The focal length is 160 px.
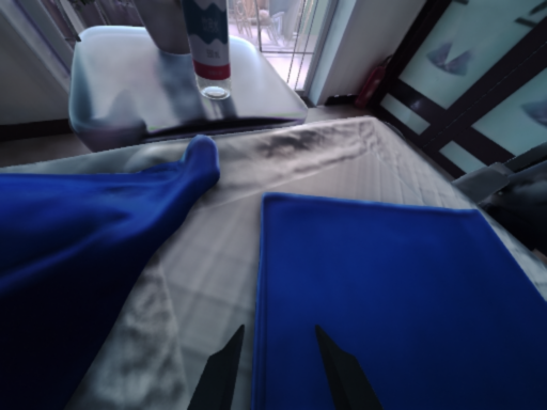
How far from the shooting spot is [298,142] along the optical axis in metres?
0.282

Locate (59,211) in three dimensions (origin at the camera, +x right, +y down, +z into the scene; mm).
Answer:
(-147, 5, 111)

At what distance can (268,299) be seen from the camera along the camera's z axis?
14.3cm

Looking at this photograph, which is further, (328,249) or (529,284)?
(529,284)

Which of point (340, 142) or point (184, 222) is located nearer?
point (184, 222)

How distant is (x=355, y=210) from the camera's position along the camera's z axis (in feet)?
0.688

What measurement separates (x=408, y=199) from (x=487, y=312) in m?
0.150

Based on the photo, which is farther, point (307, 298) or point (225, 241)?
point (225, 241)

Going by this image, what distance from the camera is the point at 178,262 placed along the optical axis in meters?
0.155

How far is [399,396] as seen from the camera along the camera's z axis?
12.4cm

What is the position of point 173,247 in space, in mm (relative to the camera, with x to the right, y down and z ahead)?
(-99, 42, 161)

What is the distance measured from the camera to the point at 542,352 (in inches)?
6.28

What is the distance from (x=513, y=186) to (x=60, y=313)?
941 millimetres

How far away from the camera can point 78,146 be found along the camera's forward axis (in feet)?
3.395

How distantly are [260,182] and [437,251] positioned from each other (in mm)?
239

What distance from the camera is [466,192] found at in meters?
0.393

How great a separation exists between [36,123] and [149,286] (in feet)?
5.400
